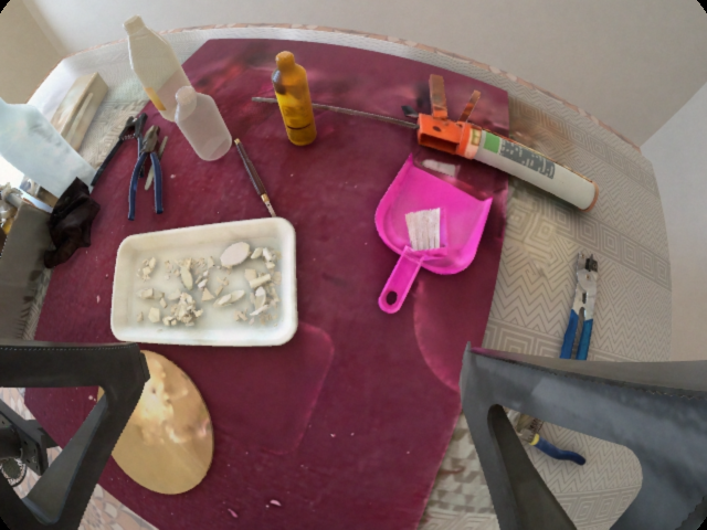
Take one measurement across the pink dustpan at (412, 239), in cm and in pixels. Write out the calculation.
Actual size ≈ 12.3 cm
Edge pixels: (375, 220), (465, 268)
Size in pixels = √((465 − 375)² + (268 − 220)²) = 102 px
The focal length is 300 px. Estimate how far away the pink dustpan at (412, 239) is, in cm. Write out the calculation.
Distance = focal length × actual size / size in pixels = 300 × 12.3 / 102 = 36.2 cm
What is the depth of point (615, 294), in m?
0.356
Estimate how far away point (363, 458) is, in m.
0.296
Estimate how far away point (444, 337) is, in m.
0.339
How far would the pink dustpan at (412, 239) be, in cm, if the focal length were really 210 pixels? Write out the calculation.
Distance = focal length × actual size / size in pixels = 210 × 12.3 / 102 = 25.3 cm
